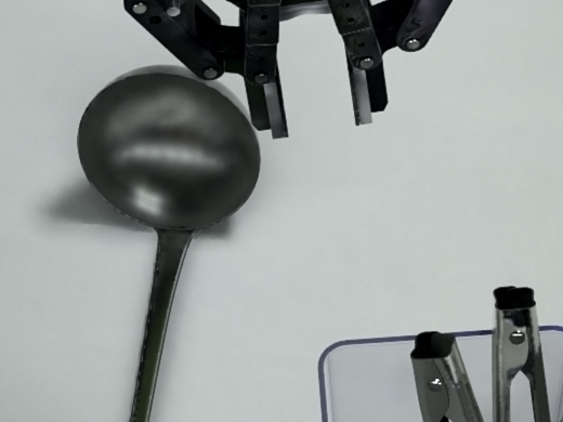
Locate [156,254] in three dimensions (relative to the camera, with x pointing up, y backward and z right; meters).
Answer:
(-0.021, -1.160, -0.061)

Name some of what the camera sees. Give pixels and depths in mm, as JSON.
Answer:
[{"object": "silver metal ladle", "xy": [206, 149], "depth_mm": 1177}]

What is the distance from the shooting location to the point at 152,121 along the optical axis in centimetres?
117.5

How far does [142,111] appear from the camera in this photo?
1171 millimetres

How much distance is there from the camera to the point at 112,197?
117.0cm

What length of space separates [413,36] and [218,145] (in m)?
0.29

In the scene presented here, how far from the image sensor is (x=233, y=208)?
1.16 m

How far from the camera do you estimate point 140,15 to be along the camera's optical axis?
875mm

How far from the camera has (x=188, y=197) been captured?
1179mm

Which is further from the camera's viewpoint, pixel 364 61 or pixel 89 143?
pixel 89 143

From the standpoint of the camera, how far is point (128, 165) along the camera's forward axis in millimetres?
1178

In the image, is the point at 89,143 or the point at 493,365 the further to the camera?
the point at 89,143

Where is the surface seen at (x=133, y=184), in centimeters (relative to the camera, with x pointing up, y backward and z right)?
(1.3, -117.9, -7.3)

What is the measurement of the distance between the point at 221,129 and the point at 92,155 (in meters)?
0.07

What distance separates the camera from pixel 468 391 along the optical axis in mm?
915

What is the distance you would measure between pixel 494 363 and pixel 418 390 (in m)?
0.04
